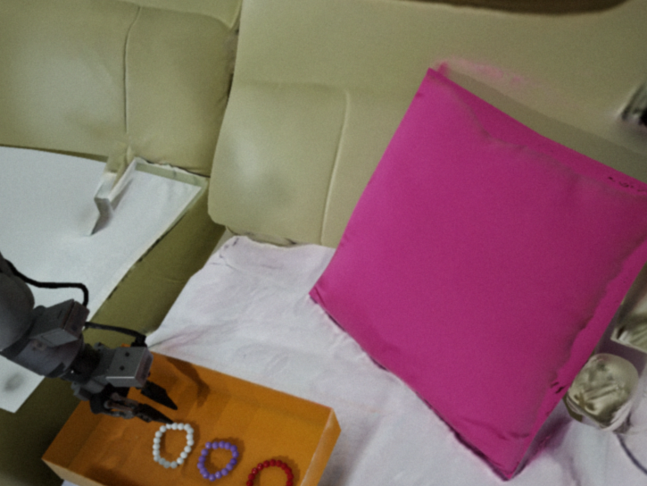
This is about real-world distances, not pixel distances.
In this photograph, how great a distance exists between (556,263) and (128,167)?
0.861 metres

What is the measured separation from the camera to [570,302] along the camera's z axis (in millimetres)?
846

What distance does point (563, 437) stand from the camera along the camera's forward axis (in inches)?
35.72

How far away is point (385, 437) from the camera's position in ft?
3.054

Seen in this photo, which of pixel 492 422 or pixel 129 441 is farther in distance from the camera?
pixel 129 441

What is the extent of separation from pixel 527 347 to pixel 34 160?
1.086 m

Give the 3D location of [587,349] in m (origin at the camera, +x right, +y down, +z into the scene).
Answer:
(0.335, 0.135, 0.854)

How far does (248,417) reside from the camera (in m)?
0.980

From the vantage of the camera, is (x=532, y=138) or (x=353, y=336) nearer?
(x=532, y=138)

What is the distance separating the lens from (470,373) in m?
0.881

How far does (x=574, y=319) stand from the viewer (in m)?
0.847

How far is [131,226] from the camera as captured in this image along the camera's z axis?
1.272 meters

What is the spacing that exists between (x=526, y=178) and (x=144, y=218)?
0.730 metres

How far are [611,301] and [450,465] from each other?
0.988 feet

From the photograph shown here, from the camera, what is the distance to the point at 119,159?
1.317 meters

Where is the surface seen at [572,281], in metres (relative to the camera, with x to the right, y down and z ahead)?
(0.313, 0.049, 0.846)

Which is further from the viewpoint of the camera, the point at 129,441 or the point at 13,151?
the point at 13,151
